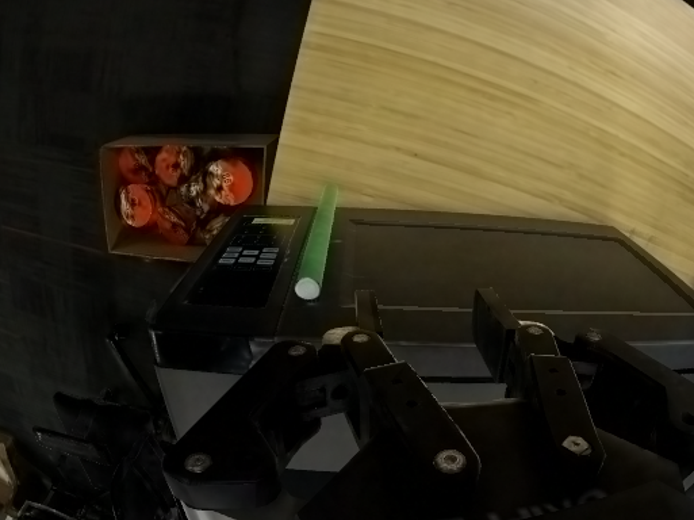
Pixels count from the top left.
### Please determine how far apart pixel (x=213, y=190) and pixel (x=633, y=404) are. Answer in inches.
47.6 inches.

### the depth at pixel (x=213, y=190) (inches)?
46.8 inches.

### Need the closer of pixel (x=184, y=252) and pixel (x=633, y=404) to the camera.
Pixel (x=633, y=404).

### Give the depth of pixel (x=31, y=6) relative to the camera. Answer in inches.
42.1 inches.

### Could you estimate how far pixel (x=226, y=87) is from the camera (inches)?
48.6 inches.

